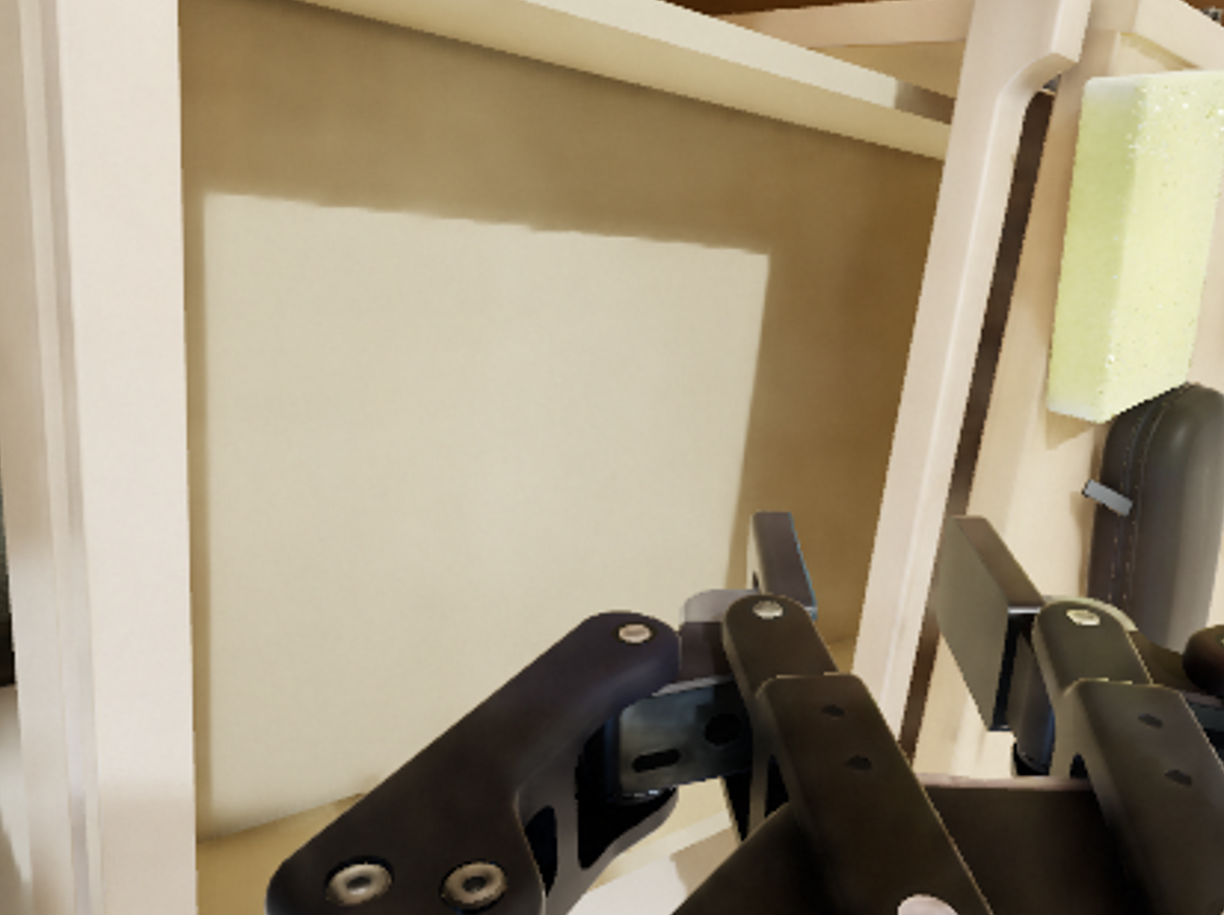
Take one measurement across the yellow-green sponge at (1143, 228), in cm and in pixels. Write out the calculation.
Real span ≈ 11.2 cm
Edge pixels: (1120, 414), (1164, 71)
Apparent span = √((1164 - 1120)² + (414 - 71)²) = 346 px
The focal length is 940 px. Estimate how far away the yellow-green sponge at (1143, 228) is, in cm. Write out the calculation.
Distance = focal length · real span / apparent span = 940 · 11.2 / 346 = 30.4 cm
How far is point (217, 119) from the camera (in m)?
0.306
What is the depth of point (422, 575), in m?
0.405
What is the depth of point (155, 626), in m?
0.221
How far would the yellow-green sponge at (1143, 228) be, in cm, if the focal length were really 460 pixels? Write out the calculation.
Distance = focal length · real span / apparent span = 460 · 11.2 / 346 = 14.9 cm
